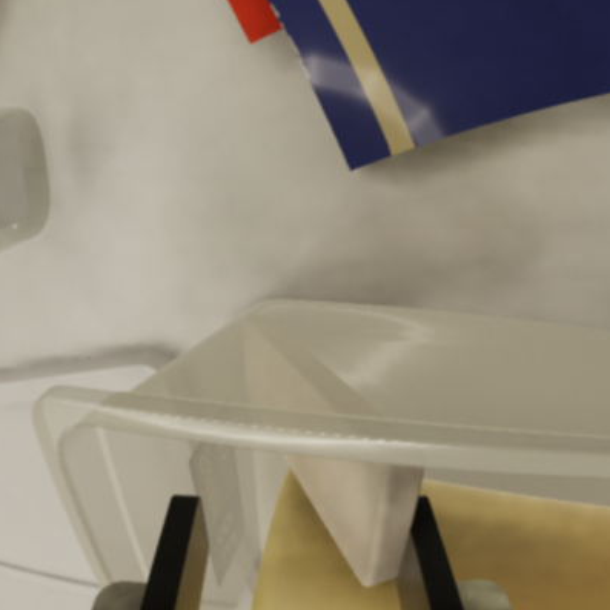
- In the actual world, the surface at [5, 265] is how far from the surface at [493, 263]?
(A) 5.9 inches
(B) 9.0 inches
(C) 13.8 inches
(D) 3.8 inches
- B
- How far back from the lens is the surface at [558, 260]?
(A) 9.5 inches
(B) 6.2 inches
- B
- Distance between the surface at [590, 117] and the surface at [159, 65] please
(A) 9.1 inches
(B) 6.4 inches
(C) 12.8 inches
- B
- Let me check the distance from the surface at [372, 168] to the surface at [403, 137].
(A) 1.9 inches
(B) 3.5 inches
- A
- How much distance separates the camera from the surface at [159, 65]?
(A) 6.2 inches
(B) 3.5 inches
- A
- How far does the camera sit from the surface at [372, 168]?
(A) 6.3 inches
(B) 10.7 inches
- A
